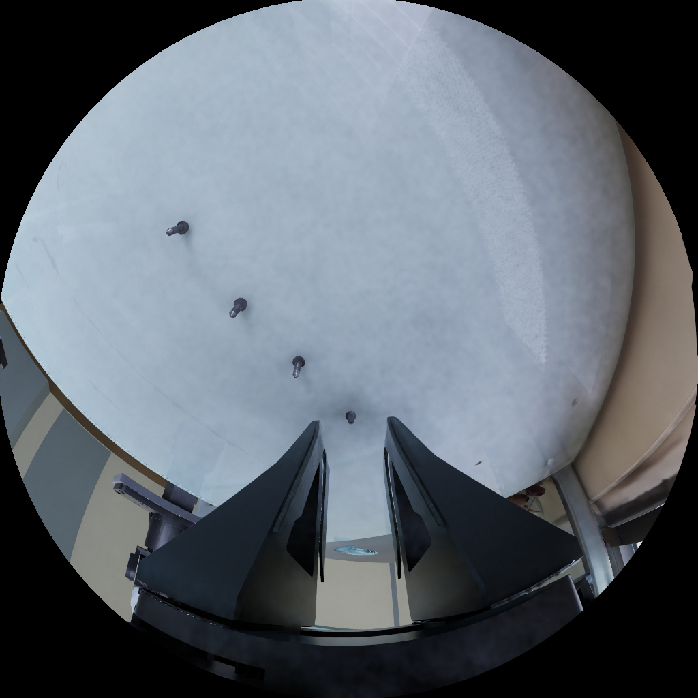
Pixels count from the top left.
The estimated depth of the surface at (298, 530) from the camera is 6.6 centimeters.
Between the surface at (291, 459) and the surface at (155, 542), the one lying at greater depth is the surface at (155, 542).
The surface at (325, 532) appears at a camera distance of 7.1 centimeters.
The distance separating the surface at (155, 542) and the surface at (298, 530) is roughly 33.5 centimeters.
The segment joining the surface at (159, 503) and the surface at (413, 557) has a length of 34.5 centimeters.
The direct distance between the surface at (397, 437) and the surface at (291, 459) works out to 3.5 centimeters.
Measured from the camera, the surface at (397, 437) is 7.5 centimeters away.
